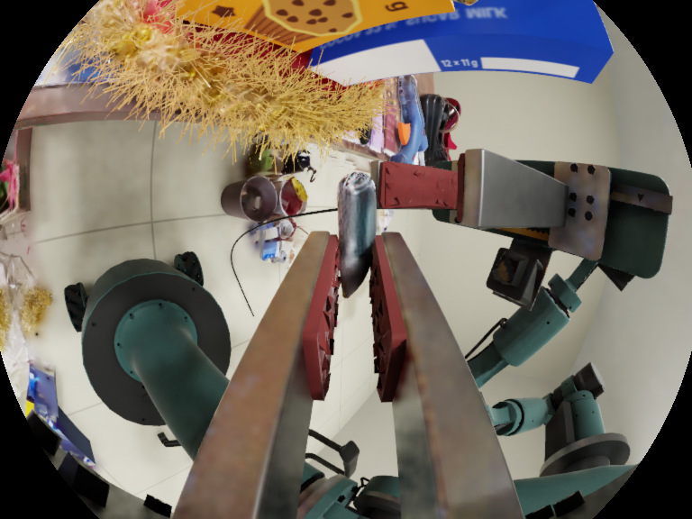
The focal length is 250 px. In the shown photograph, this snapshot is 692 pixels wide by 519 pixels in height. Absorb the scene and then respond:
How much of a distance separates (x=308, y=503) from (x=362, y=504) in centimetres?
7.7

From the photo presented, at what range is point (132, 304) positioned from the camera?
43.1cm

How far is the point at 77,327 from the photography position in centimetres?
37.1

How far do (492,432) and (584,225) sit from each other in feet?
0.326

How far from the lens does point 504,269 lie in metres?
0.105

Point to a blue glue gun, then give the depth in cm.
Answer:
[414,141], 41.5 cm

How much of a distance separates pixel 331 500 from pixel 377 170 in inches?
11.84

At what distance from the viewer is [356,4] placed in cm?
6.9

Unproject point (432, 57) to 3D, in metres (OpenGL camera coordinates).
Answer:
(0.051, 0.117, -0.103)

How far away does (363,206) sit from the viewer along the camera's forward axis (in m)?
0.059

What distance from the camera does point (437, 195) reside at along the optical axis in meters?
0.093

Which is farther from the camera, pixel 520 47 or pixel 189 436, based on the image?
pixel 189 436

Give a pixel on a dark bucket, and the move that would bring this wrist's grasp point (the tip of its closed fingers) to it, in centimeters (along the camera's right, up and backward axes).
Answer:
[240,199], offset (-35.7, 20.1, -68.8)

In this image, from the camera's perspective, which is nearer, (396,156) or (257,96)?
(257,96)

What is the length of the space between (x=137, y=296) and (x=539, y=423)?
890 millimetres

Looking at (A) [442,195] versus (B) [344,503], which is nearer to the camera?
(A) [442,195]

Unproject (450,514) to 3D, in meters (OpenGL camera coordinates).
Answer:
(0.008, -0.019, -0.010)

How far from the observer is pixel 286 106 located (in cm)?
12.0

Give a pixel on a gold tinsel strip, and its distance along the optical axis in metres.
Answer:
(177, 61), 0.065 metres

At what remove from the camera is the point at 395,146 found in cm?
41.4
